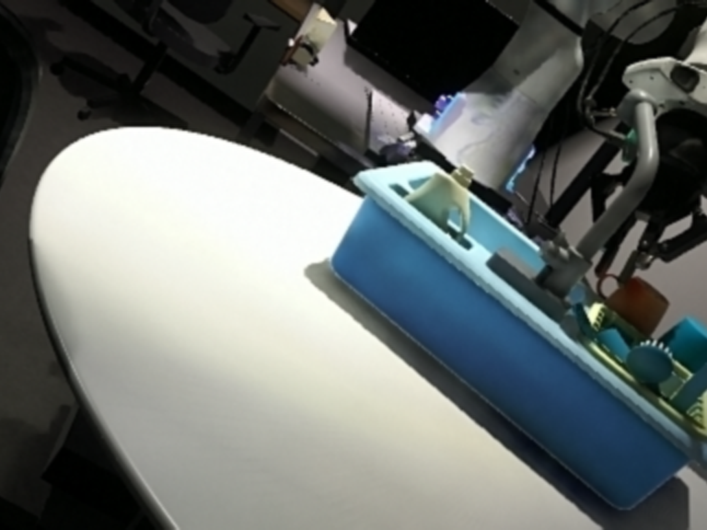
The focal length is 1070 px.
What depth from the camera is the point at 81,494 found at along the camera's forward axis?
81.38 inches

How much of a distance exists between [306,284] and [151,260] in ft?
0.619

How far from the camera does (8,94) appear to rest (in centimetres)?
64.2

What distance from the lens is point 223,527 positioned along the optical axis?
554mm

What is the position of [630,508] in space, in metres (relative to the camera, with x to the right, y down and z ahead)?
(0.241, 0.212, 0.932)

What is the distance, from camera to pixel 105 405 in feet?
1.897

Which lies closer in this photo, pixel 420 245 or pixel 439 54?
pixel 420 245

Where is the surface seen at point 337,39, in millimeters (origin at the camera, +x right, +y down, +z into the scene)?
(-33, -471, 2231)

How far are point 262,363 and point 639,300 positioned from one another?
1.587ft

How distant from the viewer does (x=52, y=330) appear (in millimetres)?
614

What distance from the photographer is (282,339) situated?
79.6 centimetres

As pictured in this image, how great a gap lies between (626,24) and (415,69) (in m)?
0.776

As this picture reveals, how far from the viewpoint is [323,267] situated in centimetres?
98.6

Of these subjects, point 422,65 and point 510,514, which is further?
point 422,65

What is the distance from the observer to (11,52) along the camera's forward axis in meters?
0.600

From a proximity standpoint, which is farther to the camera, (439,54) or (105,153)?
(439,54)

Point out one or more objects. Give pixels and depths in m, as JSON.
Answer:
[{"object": "yellow green dish rack", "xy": [643, 391], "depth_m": 0.895}, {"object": "blue toy sink", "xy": [514, 282], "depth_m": 0.926}]

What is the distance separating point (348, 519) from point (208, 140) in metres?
0.550
